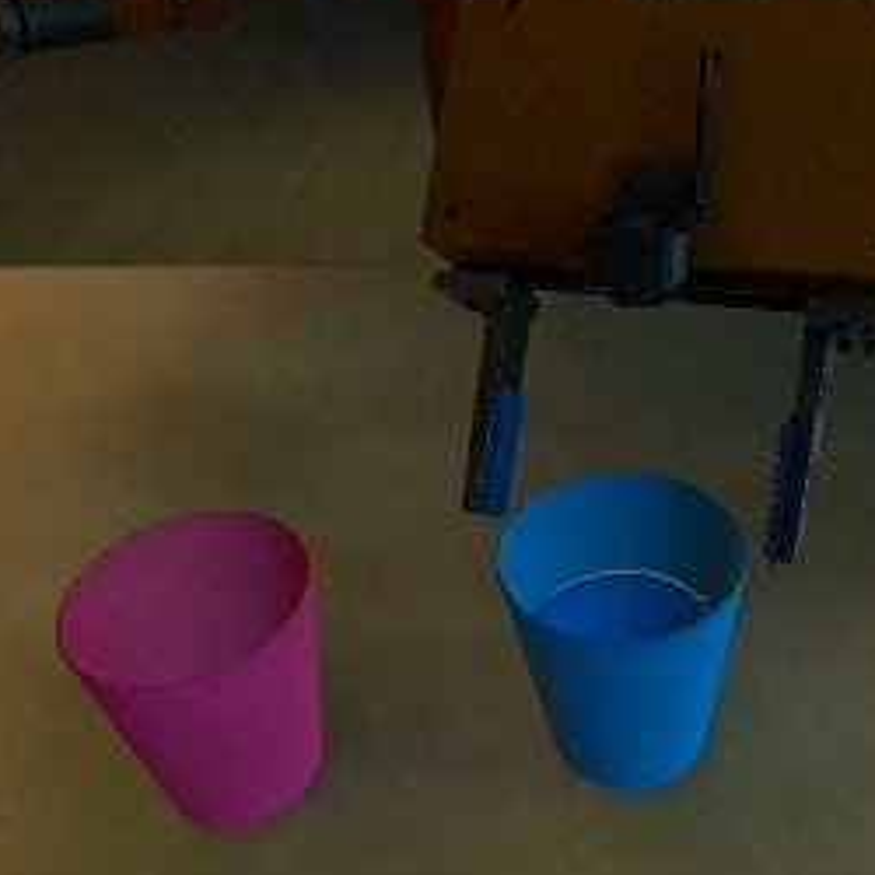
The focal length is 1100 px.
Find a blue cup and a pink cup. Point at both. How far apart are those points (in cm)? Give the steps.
Blue cup: pixel (614, 621), depth ~ 36.3 cm
Pink cup: pixel (215, 621), depth ~ 38.5 cm
Offset in the image plane ~ 13.8 cm
Depth offset = 38.5 - 36.3 = 2.2 cm
Distance = sqrt(offset in the image plane**2 + depth offset**2) = sqrt(13.8**2 + 2.2**2) = 14.0 cm
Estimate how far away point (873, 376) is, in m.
0.541
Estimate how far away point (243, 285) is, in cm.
67.8
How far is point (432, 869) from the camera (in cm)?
34.2
